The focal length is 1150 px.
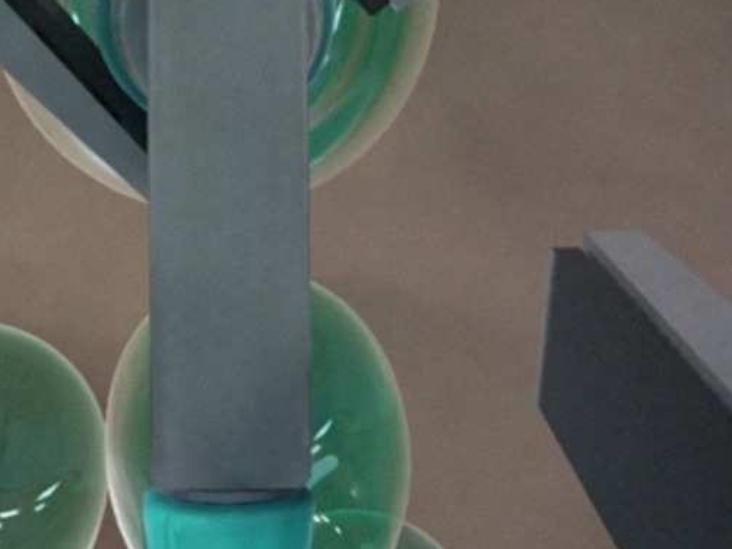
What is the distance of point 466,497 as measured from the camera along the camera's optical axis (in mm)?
395

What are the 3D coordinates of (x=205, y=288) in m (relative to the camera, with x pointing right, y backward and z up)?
(-0.014, -0.096, -0.001)

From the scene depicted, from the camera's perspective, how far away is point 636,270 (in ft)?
0.25

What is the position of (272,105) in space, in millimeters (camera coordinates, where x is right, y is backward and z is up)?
(-8, -97, 14)

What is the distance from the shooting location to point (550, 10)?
1.160ft

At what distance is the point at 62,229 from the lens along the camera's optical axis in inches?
13.87

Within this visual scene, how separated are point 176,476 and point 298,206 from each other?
0.03 metres

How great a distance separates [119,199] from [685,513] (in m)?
0.31

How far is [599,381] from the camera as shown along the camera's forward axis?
7.3cm

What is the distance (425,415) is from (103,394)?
0.351ft

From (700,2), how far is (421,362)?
0.14 meters

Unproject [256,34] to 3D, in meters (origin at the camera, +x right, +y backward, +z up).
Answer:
(-0.009, -0.097, 0.020)

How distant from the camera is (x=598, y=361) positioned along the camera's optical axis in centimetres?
7.3

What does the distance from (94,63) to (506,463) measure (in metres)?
0.28

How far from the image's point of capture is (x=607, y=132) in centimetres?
36.6

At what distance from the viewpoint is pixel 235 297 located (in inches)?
3.79

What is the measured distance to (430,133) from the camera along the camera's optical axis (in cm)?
35.9
